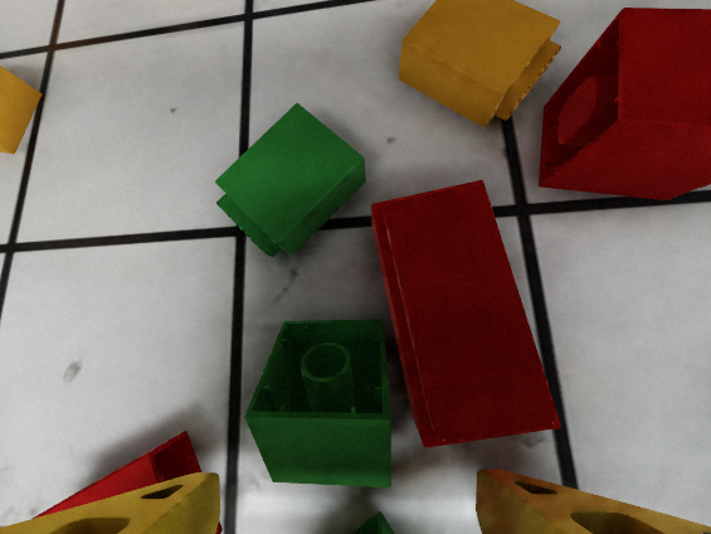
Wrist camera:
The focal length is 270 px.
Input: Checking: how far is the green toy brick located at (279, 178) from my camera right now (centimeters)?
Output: The depth is 8.4 centimeters.
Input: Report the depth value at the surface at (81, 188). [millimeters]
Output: 107 millimeters.
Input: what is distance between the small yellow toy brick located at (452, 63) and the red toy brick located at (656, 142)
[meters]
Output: Close to 0.058 meters.
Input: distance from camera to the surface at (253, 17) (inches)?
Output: Looks like 4.6 inches.
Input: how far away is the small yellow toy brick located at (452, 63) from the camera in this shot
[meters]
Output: Depth: 0.087 meters.
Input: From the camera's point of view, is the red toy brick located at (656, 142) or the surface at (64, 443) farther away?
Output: The more distant is the surface at (64, 443).
